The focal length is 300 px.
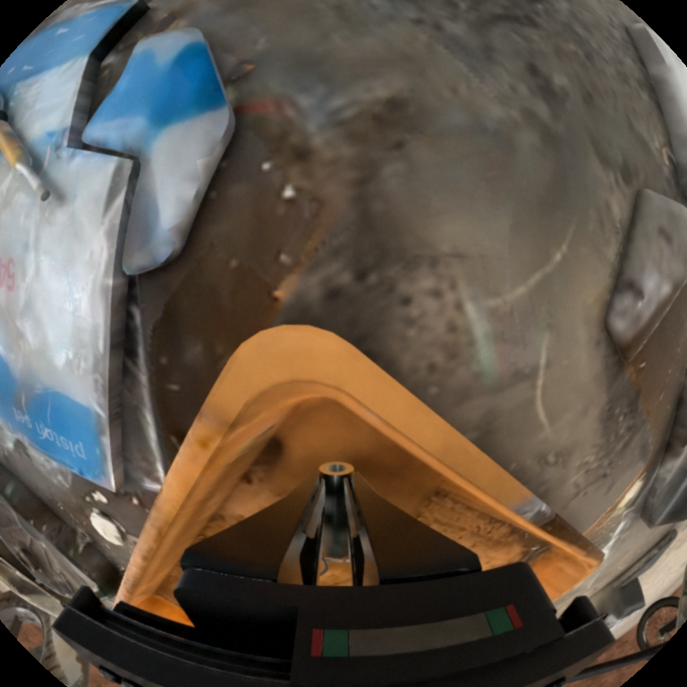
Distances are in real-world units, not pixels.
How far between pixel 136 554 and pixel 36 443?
0.118m

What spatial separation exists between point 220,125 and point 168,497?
0.463 ft

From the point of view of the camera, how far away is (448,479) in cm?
13.8

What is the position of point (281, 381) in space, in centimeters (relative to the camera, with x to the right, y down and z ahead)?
(-1.6, 1.0, 7.8)

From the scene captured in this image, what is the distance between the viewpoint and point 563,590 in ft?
0.459

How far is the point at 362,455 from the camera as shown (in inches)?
5.30

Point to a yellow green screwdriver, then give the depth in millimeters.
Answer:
(38, 183), 73 millimeters

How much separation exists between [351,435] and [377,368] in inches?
2.48

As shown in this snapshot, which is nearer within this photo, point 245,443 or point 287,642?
point 287,642

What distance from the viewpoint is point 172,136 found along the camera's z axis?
84mm

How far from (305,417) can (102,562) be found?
0.290 meters

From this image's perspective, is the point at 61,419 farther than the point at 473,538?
No

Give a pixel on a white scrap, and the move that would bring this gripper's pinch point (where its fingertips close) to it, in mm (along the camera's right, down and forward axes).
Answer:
(97, 519), offset (-190, 76, 34)

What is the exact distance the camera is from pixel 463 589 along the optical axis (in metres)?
0.038

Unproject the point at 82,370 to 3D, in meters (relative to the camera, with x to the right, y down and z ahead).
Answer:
(-0.130, 0.014, 0.112)

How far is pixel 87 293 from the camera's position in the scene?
101 mm

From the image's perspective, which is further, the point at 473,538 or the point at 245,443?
the point at 473,538

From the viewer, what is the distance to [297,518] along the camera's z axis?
0.229 feet

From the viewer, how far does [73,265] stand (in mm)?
97
